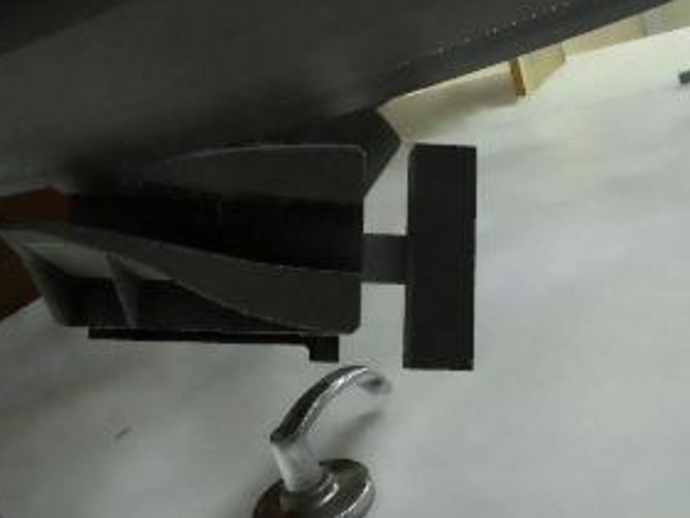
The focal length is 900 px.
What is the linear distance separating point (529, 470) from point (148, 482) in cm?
33.8

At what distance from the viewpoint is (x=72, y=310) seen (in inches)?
12.16

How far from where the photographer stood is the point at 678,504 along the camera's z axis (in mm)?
503

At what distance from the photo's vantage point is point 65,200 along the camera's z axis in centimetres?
162.8

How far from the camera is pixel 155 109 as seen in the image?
179 millimetres

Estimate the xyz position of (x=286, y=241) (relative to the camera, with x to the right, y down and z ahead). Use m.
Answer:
(-0.020, -0.006, 0.321)

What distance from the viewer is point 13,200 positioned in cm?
153.9

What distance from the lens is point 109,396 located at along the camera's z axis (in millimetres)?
988

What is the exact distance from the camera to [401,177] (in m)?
1.505

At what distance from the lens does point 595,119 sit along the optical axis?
1448 mm

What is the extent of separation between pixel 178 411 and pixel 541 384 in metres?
0.374

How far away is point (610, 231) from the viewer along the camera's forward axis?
945mm

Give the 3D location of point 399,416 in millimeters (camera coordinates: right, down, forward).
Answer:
(45, 127, 720)

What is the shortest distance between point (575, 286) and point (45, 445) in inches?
21.51

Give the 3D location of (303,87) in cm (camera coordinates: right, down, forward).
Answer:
(-0.8, -3.4, 17.7)
